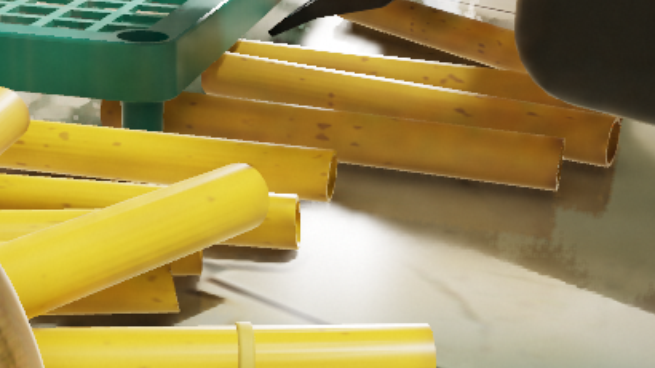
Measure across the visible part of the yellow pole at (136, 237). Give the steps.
Physical size ≈ 1.9 cm
Edge pixels: (122, 201), (150, 270)
Size in pixels = √((150 - 122)² + (270 - 201)²) = 74 px
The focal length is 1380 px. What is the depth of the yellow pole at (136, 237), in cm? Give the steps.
Depth = focal length · physical size / size in pixels = 1380 · 1.9 / 74 = 35.4 cm
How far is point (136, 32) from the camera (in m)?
0.524
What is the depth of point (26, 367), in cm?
29.0
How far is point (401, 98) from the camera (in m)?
0.557
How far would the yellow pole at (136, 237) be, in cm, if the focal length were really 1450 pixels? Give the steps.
Depth = focal length · physical size / size in pixels = 1450 · 1.9 / 74 = 37.2 cm
